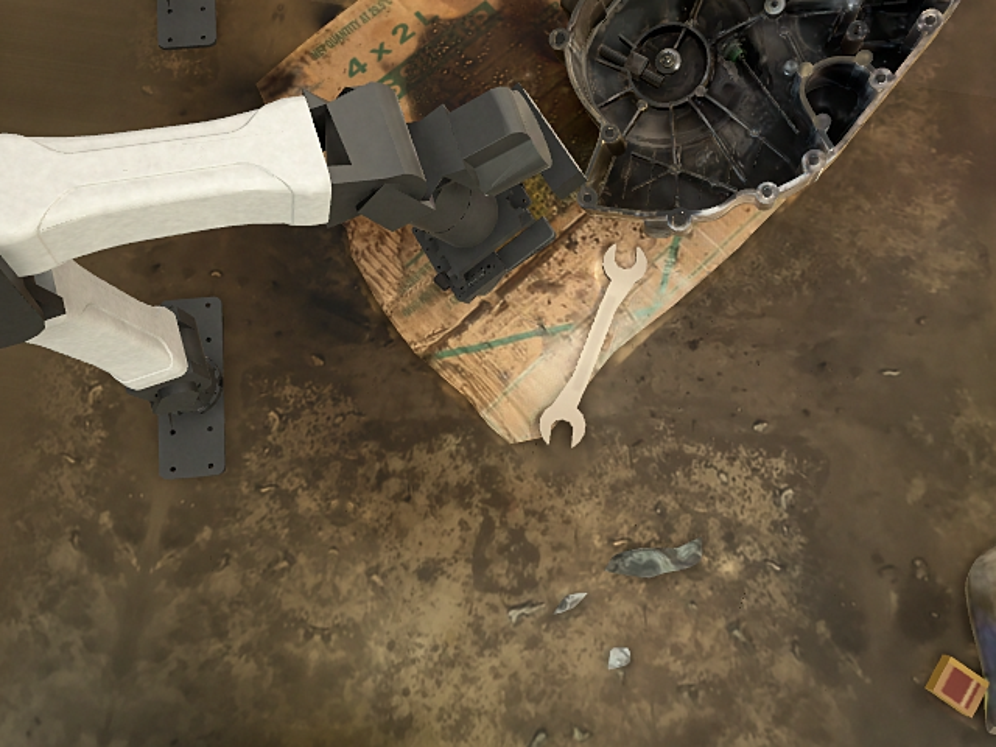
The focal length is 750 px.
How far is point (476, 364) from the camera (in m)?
0.82
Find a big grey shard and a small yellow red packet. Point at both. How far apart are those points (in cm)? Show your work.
Big grey shard: pixel (648, 564), depth ≈ 77.5 cm
Small yellow red packet: pixel (948, 680), depth ≈ 75.5 cm
Offset in the image plane ≈ 32.1 cm
Depth offset = 77.5 - 75.5 = 2.0 cm
Total distance = √(offset in the image plane² + depth offset²) = √(32.1² + 2.0²) = 32.2 cm
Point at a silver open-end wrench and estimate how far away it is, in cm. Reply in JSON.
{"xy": [624, 280], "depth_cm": 83.7}
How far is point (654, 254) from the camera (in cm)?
85.0
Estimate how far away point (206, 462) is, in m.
0.80
